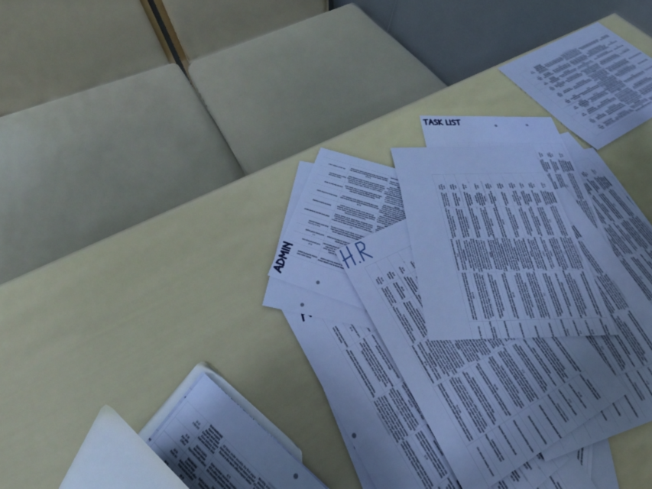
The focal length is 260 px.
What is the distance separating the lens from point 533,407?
0.289 m

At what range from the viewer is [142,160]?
735mm

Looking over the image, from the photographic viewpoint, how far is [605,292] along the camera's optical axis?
1.126 ft

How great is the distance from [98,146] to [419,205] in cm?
94.7

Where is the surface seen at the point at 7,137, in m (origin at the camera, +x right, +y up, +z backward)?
(-1.008, 0.341, -0.726)

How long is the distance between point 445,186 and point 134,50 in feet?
4.084

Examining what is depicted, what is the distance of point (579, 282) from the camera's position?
34.0cm

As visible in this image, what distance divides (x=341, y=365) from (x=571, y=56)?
67.5 centimetres

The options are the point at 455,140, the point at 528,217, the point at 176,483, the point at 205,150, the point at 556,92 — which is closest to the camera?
the point at 176,483

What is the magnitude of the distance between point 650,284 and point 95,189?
1.132 meters

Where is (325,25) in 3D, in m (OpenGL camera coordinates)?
(-0.013, 0.858, -1.014)

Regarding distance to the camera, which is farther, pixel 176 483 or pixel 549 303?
pixel 549 303

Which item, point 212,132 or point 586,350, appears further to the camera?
point 212,132

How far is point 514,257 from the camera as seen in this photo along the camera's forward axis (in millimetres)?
345

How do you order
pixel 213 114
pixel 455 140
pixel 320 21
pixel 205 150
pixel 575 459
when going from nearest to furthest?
pixel 575 459, pixel 455 140, pixel 205 150, pixel 213 114, pixel 320 21

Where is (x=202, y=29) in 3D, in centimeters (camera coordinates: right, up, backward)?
(-49.4, 85.3, -98.1)

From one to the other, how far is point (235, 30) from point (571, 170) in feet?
4.092

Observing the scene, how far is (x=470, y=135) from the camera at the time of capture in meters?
0.425

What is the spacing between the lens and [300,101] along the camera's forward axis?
85.7 centimetres

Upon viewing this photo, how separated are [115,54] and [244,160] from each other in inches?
28.91

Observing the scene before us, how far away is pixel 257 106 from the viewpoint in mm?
836

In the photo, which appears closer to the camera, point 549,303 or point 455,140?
point 549,303

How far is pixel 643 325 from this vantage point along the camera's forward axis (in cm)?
33.4
